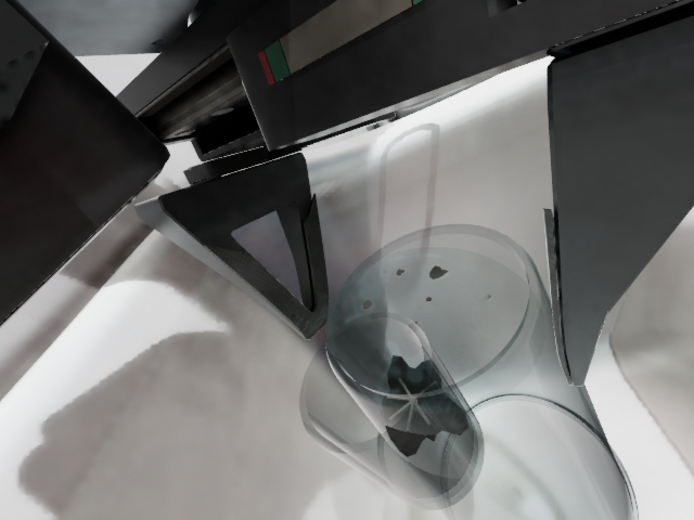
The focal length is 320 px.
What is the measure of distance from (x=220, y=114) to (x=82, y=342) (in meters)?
0.08

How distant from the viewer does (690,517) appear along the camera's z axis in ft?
0.56

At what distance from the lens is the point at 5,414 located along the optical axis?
0.09m

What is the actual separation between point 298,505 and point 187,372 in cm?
7.9

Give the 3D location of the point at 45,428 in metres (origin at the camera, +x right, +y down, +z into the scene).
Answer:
(-0.076, 0.043, 0.087)

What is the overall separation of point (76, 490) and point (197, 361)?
0.148 feet

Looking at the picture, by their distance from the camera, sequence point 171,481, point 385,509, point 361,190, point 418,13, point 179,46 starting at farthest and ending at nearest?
point 385,509, point 361,190, point 171,481, point 179,46, point 418,13

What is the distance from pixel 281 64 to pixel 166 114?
0.172 feet

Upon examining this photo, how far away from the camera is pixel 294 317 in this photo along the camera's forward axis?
0.14 m

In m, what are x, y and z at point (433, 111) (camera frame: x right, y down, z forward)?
(0.043, -0.074, 0.156)

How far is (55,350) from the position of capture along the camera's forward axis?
0.10m

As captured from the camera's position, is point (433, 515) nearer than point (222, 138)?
No

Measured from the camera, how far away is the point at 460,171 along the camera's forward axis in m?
0.16

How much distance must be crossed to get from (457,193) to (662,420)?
0.682 feet

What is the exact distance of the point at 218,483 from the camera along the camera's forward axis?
113mm

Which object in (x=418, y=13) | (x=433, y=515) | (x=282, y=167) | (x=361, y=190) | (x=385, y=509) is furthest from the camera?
(x=433, y=515)

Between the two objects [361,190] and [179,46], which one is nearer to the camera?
[179,46]

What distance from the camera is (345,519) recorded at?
0.544ft

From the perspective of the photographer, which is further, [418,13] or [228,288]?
[228,288]

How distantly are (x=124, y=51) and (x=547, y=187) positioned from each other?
17.7cm

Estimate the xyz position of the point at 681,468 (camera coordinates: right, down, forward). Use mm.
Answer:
(204, 127, 182)

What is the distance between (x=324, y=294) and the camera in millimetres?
147

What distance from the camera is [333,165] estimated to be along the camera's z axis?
163 mm
